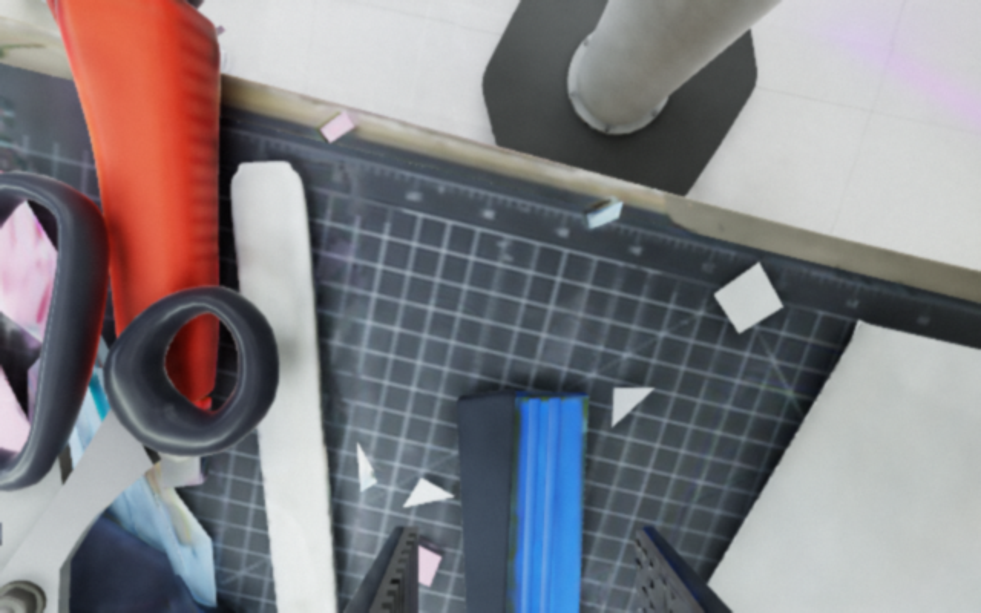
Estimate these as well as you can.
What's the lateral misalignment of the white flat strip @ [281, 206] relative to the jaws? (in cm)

Left 7.7 centimetres.

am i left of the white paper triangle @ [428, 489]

No.

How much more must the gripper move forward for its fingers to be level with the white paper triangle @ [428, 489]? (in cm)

3.2 centimetres.

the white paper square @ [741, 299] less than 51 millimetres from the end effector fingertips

No.

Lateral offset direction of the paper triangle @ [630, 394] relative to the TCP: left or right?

Right.

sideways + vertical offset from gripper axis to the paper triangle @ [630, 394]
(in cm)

Right 3.9 centimetres, up 4.6 centimetres.

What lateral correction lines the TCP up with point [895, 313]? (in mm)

Right 129 millimetres.

